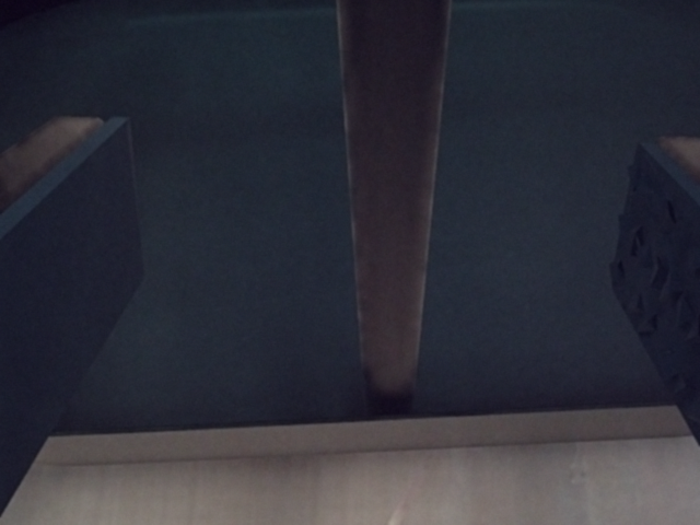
Depth to the surface at (268, 106), please.
a. 246 mm
b. 424 mm
c. 730 mm
-> a.
What's the 3D distance the surface at (664, 16) to the surface at (335, 440)?
a. 172 mm
b. 103 mm
c. 289 mm
d. 61 mm
-> a.
How far from the camera would you say the surface at (660, 46) is?
a. 413 mm
b. 254 mm
-> b.
Based on this photo, what's the distance between the surface at (544, 264) and the surface at (268, 106)?
a. 20 mm
b. 93 mm
c. 198 mm
d. 44 mm
-> b.
The surface at (539, 155) is less than 100 mm from camera, true?
a. Yes
b. No
-> b.
Is the gap between the camera and the surface at (544, 264) smaller than 500 mm?
a. No
b. Yes
-> b.
